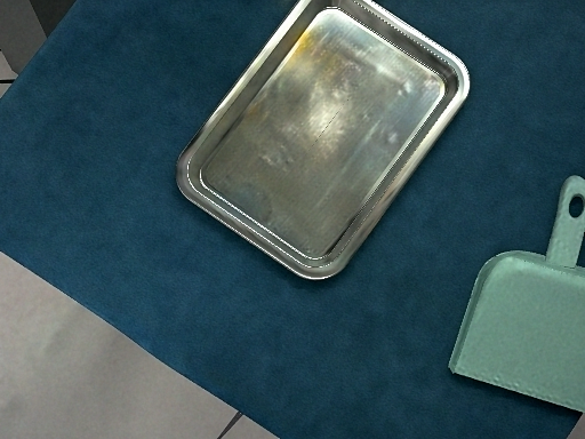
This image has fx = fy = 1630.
Would the silver metal tray at (310, 192) be more than 3 m from the camera in this shot? True or false?
=> False.
Give the depth of point (199, 183) relative to the camera. Give it in m.
=> 1.50
Tell me the distance from the viewpoint to point (387, 186). Give it in m.
=> 1.48
What's the z-distance of point (559, 310) from the camera (m)?
=> 1.45
From the camera, how far is point (363, 142) (m)?
=> 1.51
How far does point (366, 104) lie from the point of view of this shot (m)?
=> 1.52
